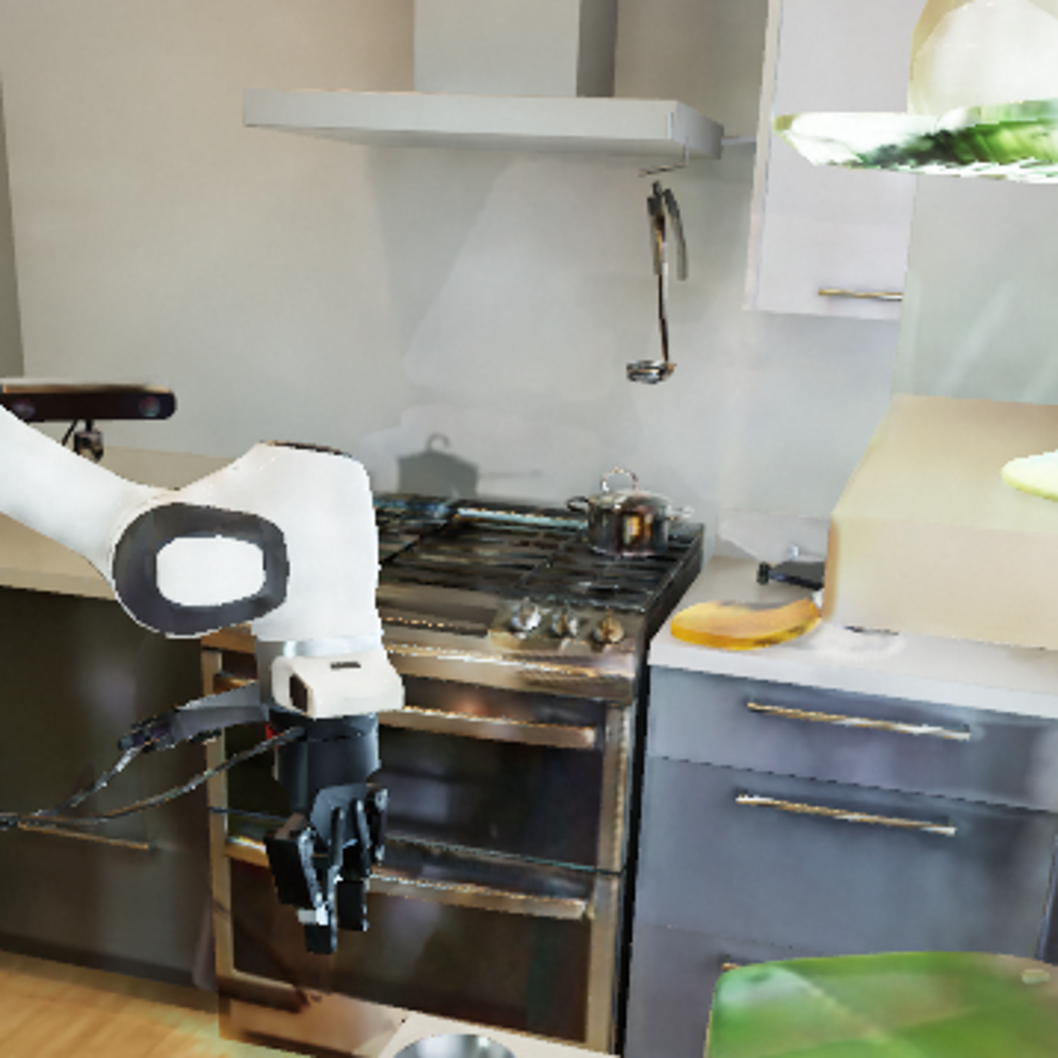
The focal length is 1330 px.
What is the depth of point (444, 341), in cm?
269.8
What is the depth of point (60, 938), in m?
2.589
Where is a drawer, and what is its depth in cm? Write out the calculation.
Position in the image: (849, 885)
Edges: (639, 840), (1045, 897)
Size in pixels = √((1045 − 639)² + (897 − 840)²) = 410 px
Real size ≈ 64.5 cm
Depth = focal length × real size / size in pixels = 1330 × 64.5 / 410 = 209.2 cm
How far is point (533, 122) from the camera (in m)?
2.046
